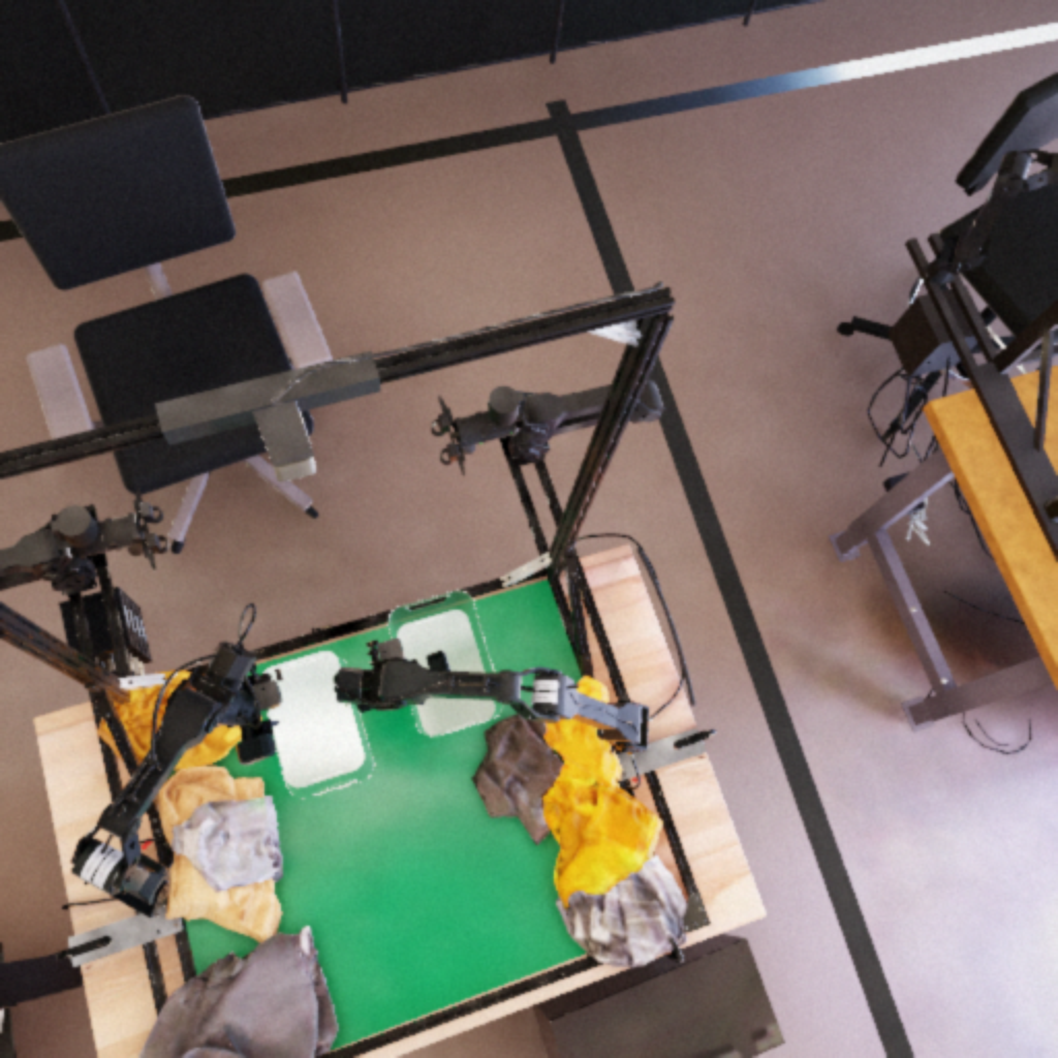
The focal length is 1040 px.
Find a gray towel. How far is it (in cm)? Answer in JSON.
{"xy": [651, 910], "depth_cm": 190.4}
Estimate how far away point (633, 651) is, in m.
2.118
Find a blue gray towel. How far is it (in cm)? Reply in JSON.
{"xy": [222, 827], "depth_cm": 186.8}
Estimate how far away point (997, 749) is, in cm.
297.9
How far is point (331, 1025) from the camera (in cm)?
182.6
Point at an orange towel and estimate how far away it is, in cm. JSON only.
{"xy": [594, 850], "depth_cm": 192.3}
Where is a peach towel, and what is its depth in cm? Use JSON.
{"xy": [242, 916], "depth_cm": 184.7}
